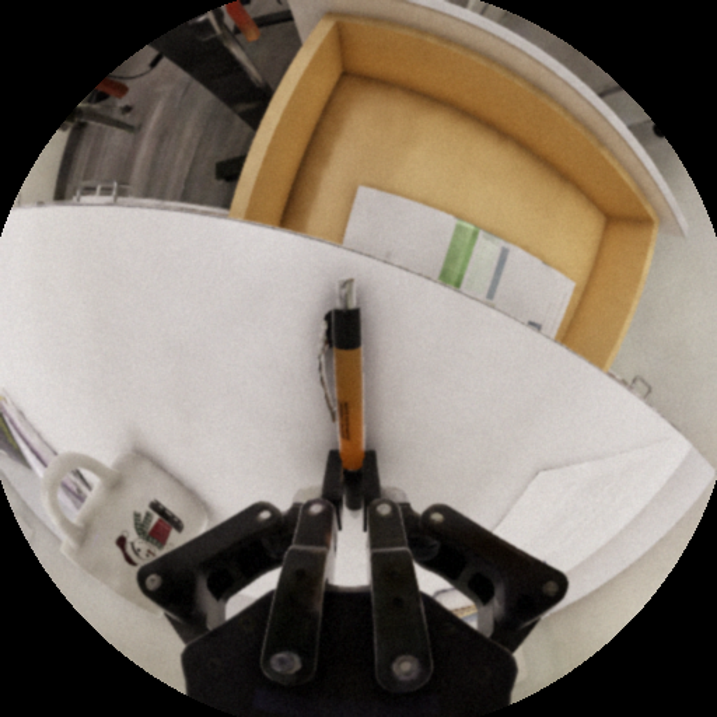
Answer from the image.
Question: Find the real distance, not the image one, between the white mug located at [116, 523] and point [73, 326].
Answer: about 13.1 centimetres

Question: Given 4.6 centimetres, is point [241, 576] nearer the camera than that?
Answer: no

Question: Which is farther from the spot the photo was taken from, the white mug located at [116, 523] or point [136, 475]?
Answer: point [136, 475]

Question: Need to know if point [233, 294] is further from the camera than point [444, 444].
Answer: no

